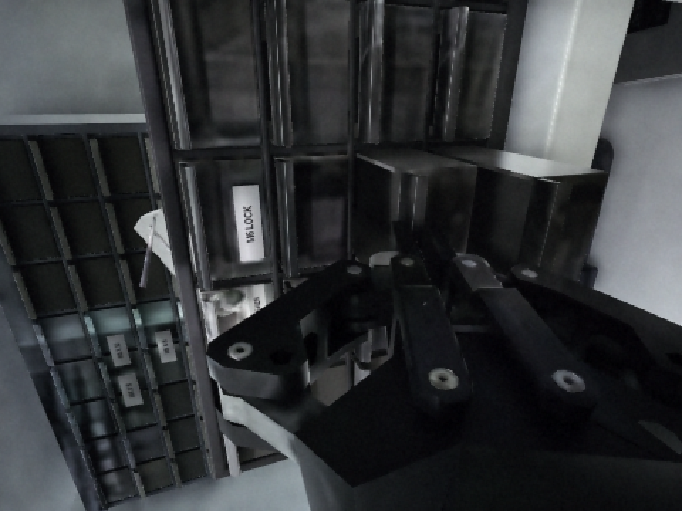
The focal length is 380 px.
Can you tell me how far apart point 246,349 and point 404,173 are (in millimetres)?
106

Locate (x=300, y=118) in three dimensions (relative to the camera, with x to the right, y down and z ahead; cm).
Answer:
(-2.0, -6.9, 19.2)

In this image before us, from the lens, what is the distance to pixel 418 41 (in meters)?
0.196

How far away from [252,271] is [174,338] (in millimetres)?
294

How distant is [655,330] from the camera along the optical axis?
0.098 meters

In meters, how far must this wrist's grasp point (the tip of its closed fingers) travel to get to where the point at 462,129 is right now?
0.093

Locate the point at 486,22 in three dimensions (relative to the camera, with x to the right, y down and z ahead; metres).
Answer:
(0.079, -0.126, 0.203)

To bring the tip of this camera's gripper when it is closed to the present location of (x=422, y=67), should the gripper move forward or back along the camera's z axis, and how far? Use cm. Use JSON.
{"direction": "forward", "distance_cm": 2.8}

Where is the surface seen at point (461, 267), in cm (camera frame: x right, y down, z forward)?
(4.0, 0.4, 12.5)

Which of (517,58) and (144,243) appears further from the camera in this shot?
(144,243)

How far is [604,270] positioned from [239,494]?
59.2cm

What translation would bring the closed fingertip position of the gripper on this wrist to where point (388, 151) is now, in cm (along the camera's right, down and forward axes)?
(-0.5, -5.4, 4.6)

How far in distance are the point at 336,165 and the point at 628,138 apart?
0.380 meters

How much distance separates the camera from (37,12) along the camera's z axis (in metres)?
0.433

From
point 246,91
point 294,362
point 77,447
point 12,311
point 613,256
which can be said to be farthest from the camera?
point 77,447

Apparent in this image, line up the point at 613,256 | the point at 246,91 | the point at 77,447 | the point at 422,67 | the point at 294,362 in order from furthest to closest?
the point at 77,447 → the point at 613,256 → the point at 422,67 → the point at 246,91 → the point at 294,362

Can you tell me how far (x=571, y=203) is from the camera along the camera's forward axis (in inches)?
6.40

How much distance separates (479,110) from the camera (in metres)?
0.222

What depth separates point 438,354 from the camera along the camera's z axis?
0.082 m

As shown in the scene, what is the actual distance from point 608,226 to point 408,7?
38.7 cm

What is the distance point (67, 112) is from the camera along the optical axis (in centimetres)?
47.7

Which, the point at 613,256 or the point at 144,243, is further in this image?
the point at 613,256

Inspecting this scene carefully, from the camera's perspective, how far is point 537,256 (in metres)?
0.158

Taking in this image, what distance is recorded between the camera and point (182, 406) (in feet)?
1.620

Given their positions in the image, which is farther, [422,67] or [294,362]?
[422,67]

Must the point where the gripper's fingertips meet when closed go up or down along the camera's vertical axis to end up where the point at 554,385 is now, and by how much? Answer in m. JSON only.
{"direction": "down", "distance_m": 0.032}

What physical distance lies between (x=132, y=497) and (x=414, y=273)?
1.982 ft
